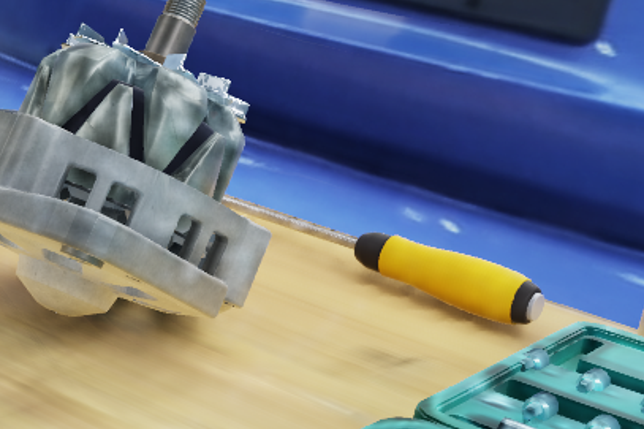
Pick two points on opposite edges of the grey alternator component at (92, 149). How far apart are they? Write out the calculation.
Actual span ≈ 9.6 cm
Edge pixels: (17, 265), (148, 64)
Span in the image = √((148 - 17)² + (265 - 64)²) = 240 px
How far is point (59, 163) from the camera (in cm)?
45.2
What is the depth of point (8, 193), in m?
0.44
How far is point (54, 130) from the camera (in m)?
0.45
